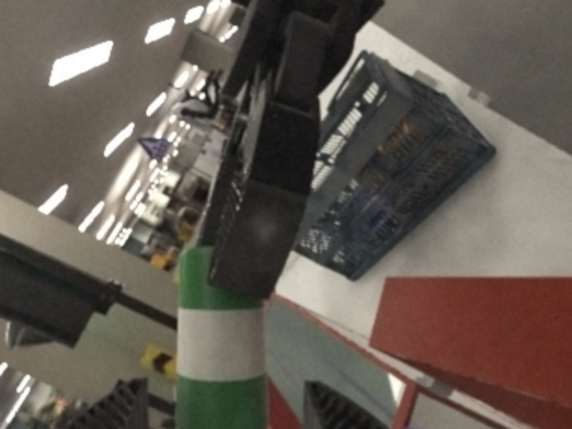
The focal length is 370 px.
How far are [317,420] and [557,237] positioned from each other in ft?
1.17

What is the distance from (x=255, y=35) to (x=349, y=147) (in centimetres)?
34.8

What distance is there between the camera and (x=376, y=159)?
20.71 inches

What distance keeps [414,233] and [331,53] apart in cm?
44.7

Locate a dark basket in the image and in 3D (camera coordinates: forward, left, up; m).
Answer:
(369, 132), at (0.493, -0.104, 0.111)

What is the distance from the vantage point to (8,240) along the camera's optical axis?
1.45m

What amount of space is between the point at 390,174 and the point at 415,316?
353 mm

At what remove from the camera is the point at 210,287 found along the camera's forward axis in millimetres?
159

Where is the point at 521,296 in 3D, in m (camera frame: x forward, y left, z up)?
(0.164, -0.087, -0.029)

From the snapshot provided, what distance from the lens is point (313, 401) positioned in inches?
5.71

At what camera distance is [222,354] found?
0.510ft

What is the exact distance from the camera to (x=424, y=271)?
1.757ft

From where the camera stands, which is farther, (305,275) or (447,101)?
(305,275)

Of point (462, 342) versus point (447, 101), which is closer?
point (462, 342)

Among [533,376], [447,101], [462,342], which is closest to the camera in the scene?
[533,376]

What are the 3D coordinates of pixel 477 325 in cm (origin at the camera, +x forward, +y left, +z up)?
(17.5, -7.6, -4.3)

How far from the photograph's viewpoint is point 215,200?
20.9 centimetres

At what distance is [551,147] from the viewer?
0.44m
